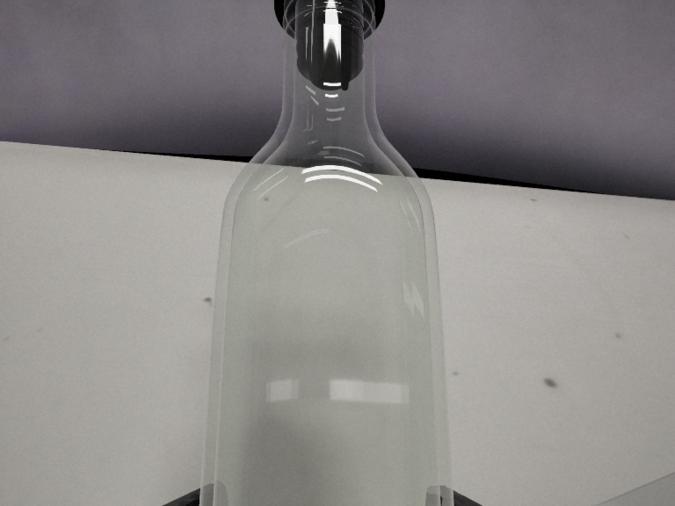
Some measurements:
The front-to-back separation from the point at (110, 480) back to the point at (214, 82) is 19.6 cm.
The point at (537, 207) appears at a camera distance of 39.4 cm.
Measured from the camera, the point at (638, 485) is 21.0 cm away.
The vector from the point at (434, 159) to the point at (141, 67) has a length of 29.0 cm.
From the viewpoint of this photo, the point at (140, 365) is 22.6 cm away.
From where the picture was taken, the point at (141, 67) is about 36.5 cm away.
